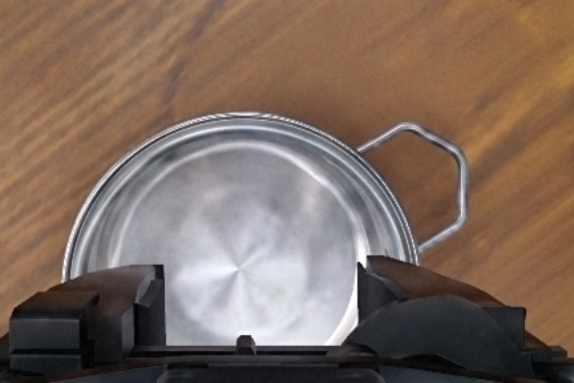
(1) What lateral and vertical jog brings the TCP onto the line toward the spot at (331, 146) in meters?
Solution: Roughly 0.02 m right and 0.04 m up.
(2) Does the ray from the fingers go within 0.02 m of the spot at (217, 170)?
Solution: Nope
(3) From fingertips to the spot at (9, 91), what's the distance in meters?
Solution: Around 0.11 m to the spot at (9, 91).
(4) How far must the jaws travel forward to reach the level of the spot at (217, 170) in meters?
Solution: 0.07 m or so.
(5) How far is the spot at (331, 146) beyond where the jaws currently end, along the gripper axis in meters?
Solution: Roughly 0.04 m.
